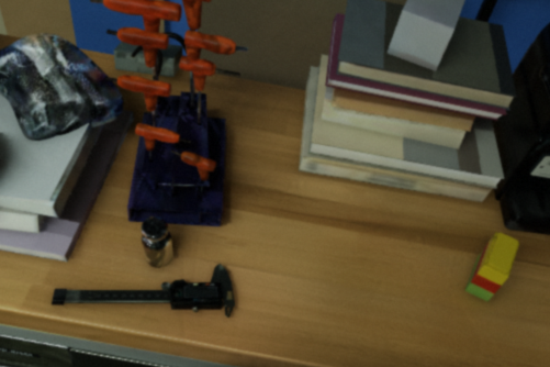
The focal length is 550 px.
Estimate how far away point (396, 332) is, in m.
0.677
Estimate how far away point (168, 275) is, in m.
0.691
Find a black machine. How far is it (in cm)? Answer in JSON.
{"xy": [536, 142], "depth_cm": 73.2}
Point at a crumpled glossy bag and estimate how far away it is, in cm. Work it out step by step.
Location: (64, 73)
Edges: (16, 41), (82, 126)
Apparent size = √((82 − 16)² + (126 − 41)²) = 108 px
True size ≈ 13.0 cm
Depth = focal length × true size ÷ apparent size = 550 × 13.0 ÷ 108 = 66.2 cm
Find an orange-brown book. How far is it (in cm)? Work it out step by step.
Location: (382, 108)
Edges: (331, 96), (471, 125)
Apparent size = √((471 − 331)² + (125 − 96)²) = 143 px
True size ≈ 20.0 cm
Depth = focal length × true size ÷ apparent size = 550 × 20.0 ÷ 143 = 76.9 cm
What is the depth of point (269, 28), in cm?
115.3
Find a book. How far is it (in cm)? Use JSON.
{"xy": [470, 56], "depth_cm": 76.7}
